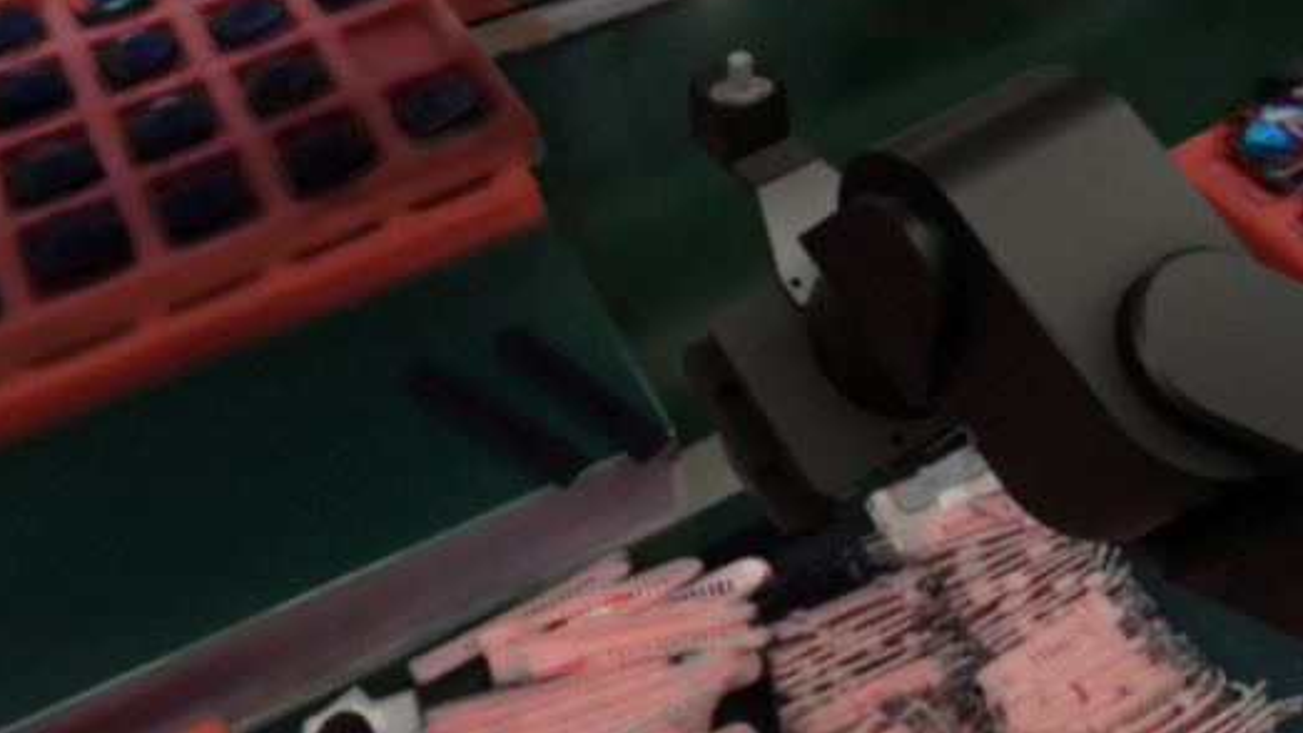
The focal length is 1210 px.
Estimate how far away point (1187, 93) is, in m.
0.932
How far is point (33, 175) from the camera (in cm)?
70.6
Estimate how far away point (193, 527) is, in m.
0.593
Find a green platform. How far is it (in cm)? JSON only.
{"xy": [213, 589], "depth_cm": 56.8}
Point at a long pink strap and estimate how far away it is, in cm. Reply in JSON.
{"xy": [454, 651], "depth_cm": 61.5}
